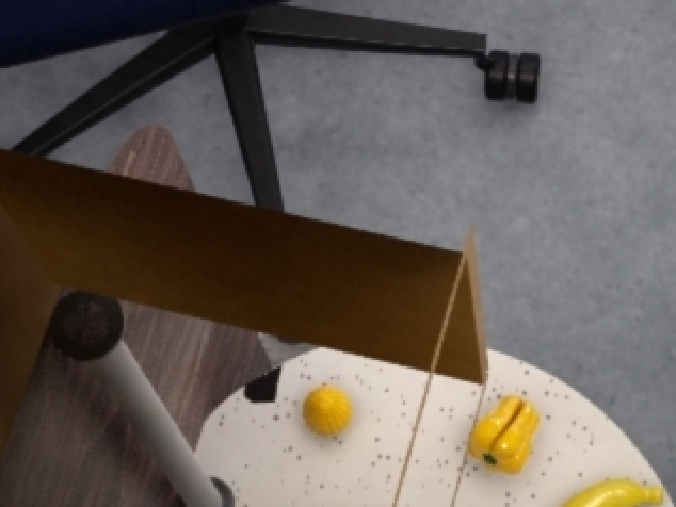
If you measured straight from pixel (77, 22) to the yellow bell pepper @ (514, 420) with a ruler, what would you get, in m? No need to be exact.
=> 0.6 metres
Which is more close to camera, pixel (124, 150) or the yellow bell pepper @ (514, 420)?
=> pixel (124, 150)
Estimate the camera's range to pixel (286, 382). Use m. No need to be exact.
=> 1.6 metres
How far does pixel (374, 43) lie from the point of view of this shot, in m? No need to be exact.
=> 2.2 metres
dist pixel (124, 150) to pixel (274, 50), in m? No need to be exact.
=> 1.1 metres
Not the pixel distance, the real one: how far is pixel (286, 382) from pixel (374, 43), in m? No need to be exact.
=> 0.7 metres
how much further is pixel (77, 22) than pixel (367, 348) from the cam
Use m. No need to be exact.
=> 0.7 metres
